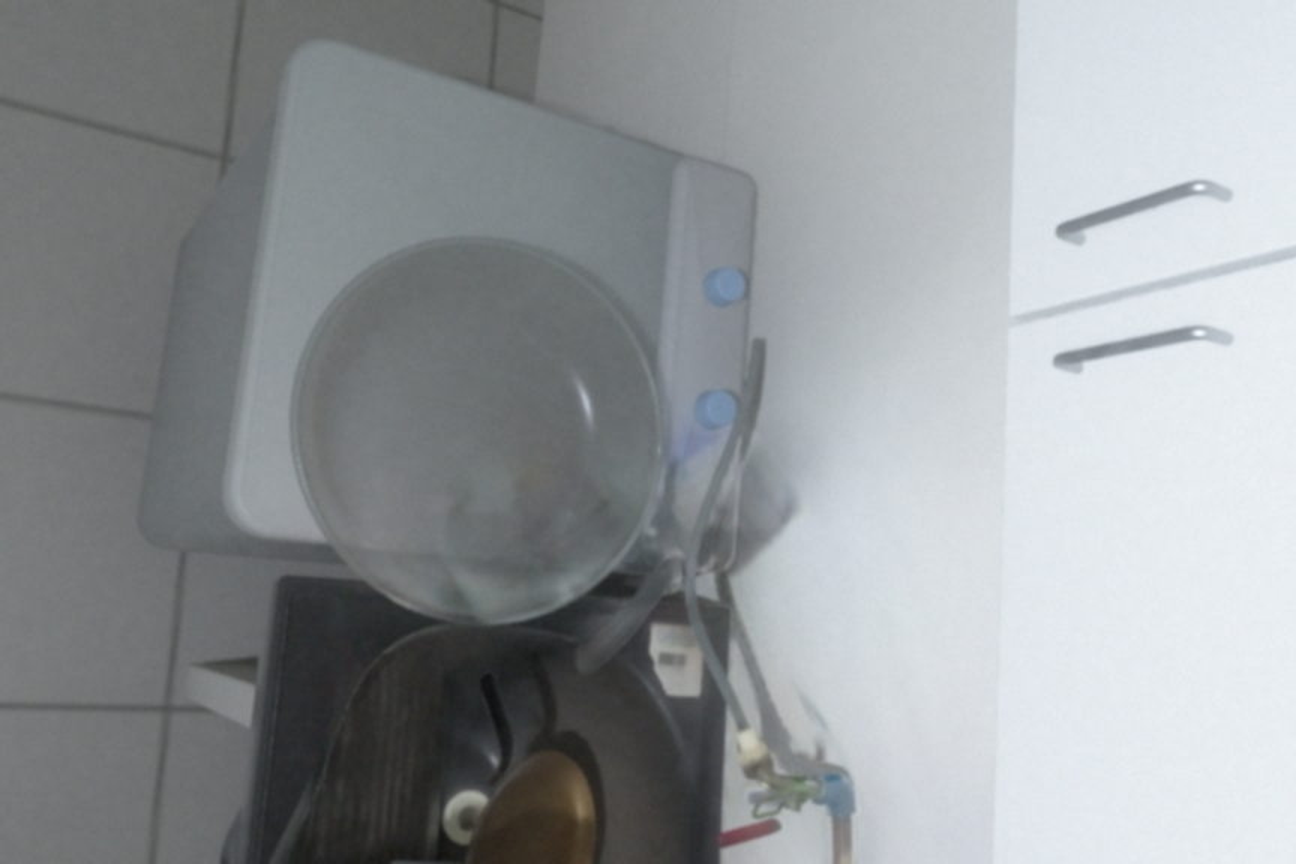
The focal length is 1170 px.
Question: Measure the width of the clear plastic bowl near 477,386 from the image.
(A) 0.2 m
(B) 0.4 m
(C) 0.8 m
(D) 0.1 m
Answer: (B)

Question: How distant is the clear plastic bowl near 477,386 from the round brown dish near 558,798?
(A) 2.0 m
(B) 1.0 m
(C) 0.5 m
Answer: (C)

